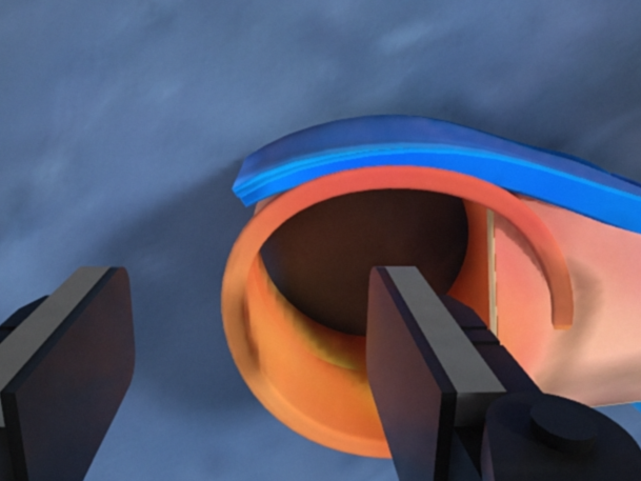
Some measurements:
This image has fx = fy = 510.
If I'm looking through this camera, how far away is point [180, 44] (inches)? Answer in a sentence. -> Point [180, 44] sits 5.7 in from the camera.
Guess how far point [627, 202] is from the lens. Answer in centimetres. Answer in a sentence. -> In this image, the depth of point [627, 202] is roughly 10.7 cm.
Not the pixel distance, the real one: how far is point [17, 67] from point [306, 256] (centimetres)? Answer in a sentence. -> The distance of point [17, 67] from point [306, 256] is about 10.5 cm.
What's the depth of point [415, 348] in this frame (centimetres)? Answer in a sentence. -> The distance from the camera to point [415, 348] is 6.3 cm.
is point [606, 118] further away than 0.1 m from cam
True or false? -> true
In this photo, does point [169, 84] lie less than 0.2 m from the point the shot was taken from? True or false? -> true
